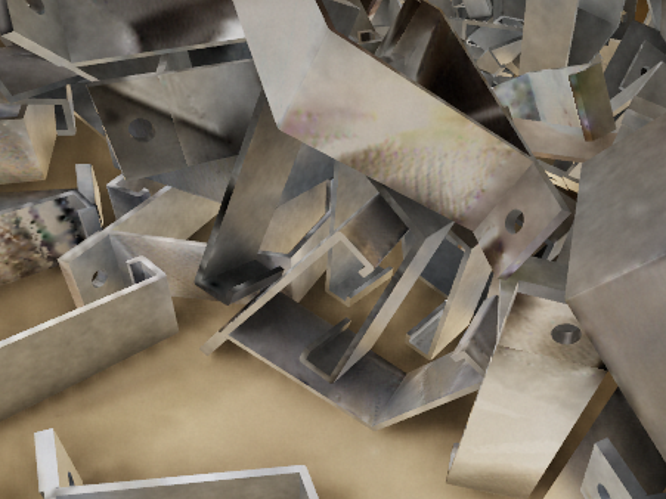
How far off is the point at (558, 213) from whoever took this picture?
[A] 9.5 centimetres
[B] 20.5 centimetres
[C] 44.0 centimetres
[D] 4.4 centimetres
A

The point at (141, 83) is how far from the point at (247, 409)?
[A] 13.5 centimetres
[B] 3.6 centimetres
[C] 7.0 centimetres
C

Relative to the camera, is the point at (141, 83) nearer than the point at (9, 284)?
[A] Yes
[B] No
A

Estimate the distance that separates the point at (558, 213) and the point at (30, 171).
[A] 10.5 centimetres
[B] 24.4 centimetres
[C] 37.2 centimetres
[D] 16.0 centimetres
D

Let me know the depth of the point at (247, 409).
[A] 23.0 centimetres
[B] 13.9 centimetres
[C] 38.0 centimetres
B

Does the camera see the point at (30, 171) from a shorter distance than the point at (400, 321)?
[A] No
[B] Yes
A

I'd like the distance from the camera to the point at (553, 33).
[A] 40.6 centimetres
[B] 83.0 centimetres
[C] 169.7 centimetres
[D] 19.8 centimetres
D

